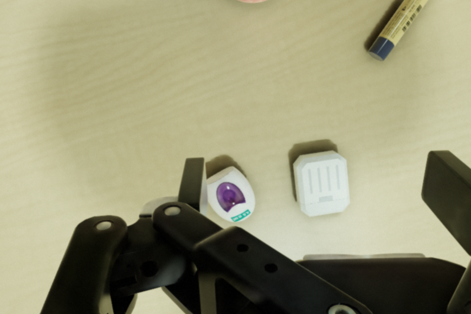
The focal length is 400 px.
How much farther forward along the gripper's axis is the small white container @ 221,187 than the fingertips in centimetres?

14.5 cm

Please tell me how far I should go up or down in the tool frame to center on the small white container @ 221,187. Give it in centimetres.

down 9.3 cm

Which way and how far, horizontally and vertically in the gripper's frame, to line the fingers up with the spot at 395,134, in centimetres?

right 11.8 cm, down 5.9 cm

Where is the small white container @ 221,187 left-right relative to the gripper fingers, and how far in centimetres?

left 3.8 cm

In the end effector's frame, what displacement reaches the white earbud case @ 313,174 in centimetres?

right 4.0 cm, down 8.4 cm, forward 15.3 cm

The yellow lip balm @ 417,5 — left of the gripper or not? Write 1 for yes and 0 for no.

0

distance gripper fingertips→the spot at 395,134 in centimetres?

22.8 cm

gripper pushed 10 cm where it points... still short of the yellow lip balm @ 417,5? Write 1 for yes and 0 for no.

1

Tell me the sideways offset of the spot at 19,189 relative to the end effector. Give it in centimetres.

left 21.9 cm

